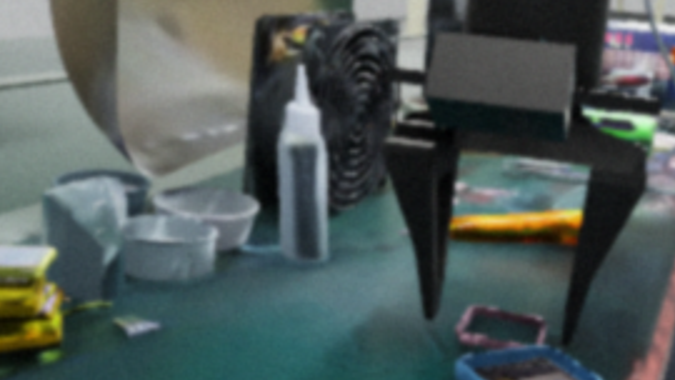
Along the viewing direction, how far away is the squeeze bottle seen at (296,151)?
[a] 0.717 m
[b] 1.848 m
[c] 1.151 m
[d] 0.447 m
[d] 0.447 m
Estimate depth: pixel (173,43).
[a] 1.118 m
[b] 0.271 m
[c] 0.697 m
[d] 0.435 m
[c] 0.697 m
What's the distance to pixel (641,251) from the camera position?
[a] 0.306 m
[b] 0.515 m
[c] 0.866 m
[b] 0.515 m
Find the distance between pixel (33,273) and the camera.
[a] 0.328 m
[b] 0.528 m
[a] 0.328 m
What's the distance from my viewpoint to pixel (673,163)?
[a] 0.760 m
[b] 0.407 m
[a] 0.760 m
